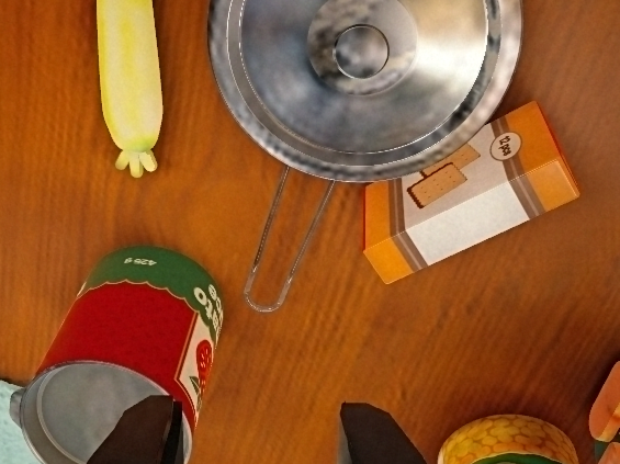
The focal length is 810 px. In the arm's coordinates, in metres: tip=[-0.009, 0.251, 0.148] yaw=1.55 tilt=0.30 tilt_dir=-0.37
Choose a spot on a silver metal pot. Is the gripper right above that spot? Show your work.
Silver metal pot: pixel (283, 180)
Spot straight below the gripper: (303, 173)
Gap right in the image: about -0.006 m
Gap up in the image: about 0.012 m
Image right, in the arm's axes = (cos(yaw), sin(yaw)) = (cos(1.55), sin(1.55)) = (0.021, 1.000)
Image up, in the arm's axes = (-sin(yaw), cos(yaw)) = (-1.000, 0.021)
Move = gap right * image right + gap up * image up = -0.006 * (0.021, 1.000) + 0.012 * (-1.000, 0.021) = (-0.012, -0.006) m
Target = tip + move = (-0.009, 0.251) + (-0.012, -0.006) = (-0.021, 0.245) m
Length of the move = sqrt((-0.012)^2 + (-0.006)^2) = 0.013 m
Lined up (within 0.02 m)? 0.013 < 0.02, so yes
